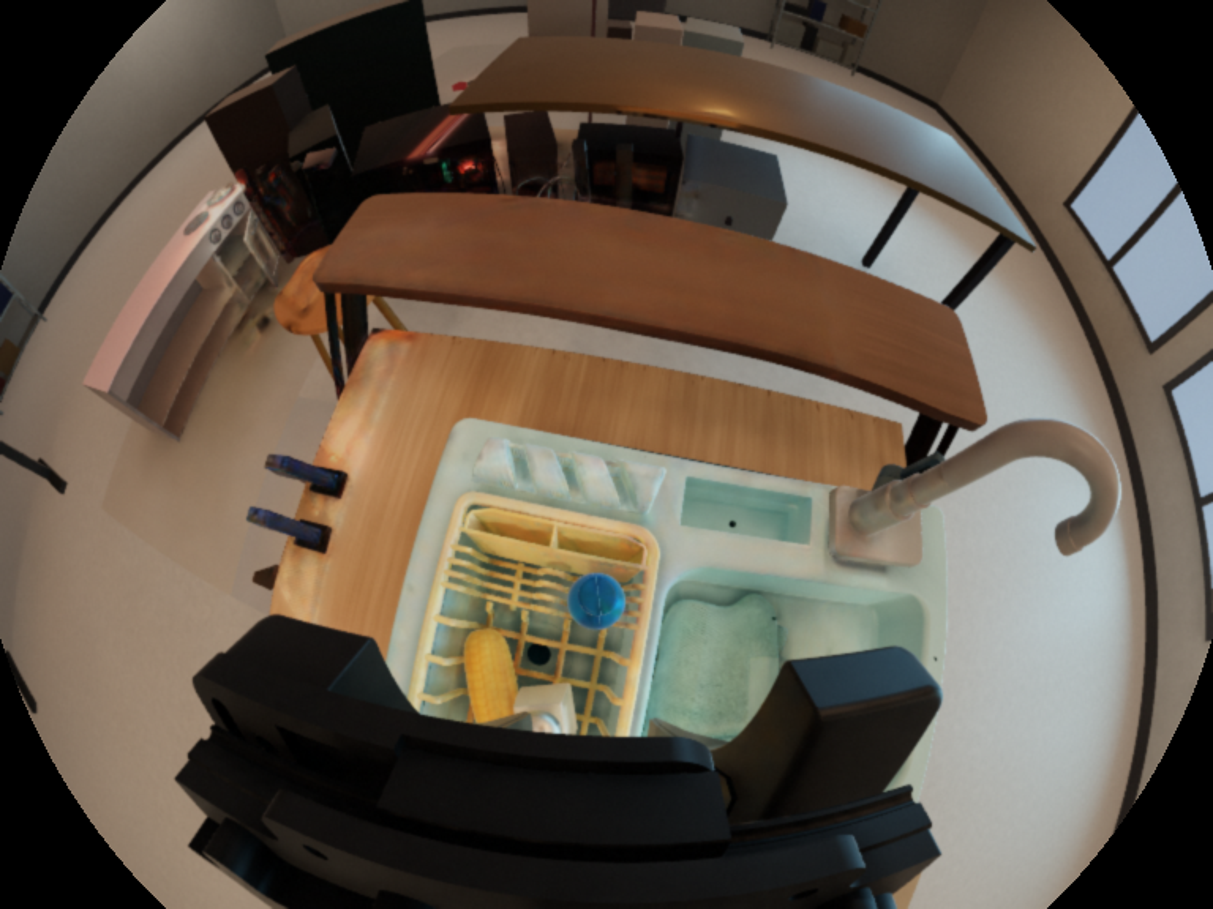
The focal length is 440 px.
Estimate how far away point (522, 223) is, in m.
0.35
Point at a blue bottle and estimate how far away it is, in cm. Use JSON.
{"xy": [602, 591], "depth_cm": 18.4}
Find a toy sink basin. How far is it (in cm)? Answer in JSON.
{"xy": [818, 597], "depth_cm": 30.1}
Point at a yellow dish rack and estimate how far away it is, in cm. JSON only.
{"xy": [559, 531], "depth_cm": 26.5}
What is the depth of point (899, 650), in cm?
4.4
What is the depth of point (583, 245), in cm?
34.2
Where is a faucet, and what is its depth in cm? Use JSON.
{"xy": [883, 548], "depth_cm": 25.9}
